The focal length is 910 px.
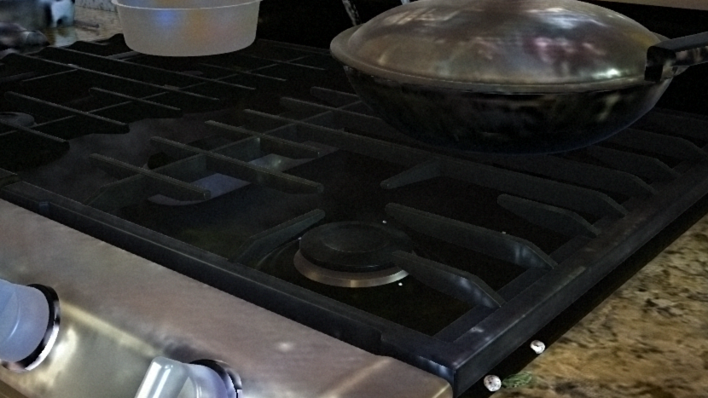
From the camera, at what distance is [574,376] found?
452 mm

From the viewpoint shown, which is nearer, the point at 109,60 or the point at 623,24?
the point at 623,24

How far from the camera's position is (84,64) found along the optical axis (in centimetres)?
98.7

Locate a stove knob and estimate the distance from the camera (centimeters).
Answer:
(19, 317), 47.7 centimeters

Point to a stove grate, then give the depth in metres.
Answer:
(466, 343), 0.434 metres

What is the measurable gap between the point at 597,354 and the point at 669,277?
11.1cm

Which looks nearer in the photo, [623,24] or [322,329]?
[322,329]

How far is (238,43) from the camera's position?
984 mm

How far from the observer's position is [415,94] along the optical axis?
0.621 metres

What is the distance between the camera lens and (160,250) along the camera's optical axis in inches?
21.21

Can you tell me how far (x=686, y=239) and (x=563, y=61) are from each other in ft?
0.469

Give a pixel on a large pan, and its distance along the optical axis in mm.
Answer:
(519, 121), 610 mm

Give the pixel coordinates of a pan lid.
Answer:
(411, 41)

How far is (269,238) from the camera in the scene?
0.533 m

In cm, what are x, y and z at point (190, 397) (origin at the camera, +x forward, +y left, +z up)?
(39.8, 7.2, -8.7)

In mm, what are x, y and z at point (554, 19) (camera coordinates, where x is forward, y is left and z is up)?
(652, -143, 129)

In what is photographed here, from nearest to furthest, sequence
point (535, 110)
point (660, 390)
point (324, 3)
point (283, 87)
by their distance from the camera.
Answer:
point (660, 390) < point (535, 110) < point (283, 87) < point (324, 3)

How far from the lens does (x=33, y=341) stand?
0.485m

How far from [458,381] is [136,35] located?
669 mm

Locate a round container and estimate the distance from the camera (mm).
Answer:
(183, 20), 940 mm

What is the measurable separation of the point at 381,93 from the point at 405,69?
27 mm

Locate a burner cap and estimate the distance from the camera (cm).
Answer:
(376, 241), 60.3 cm

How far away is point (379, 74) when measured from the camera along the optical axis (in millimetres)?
629
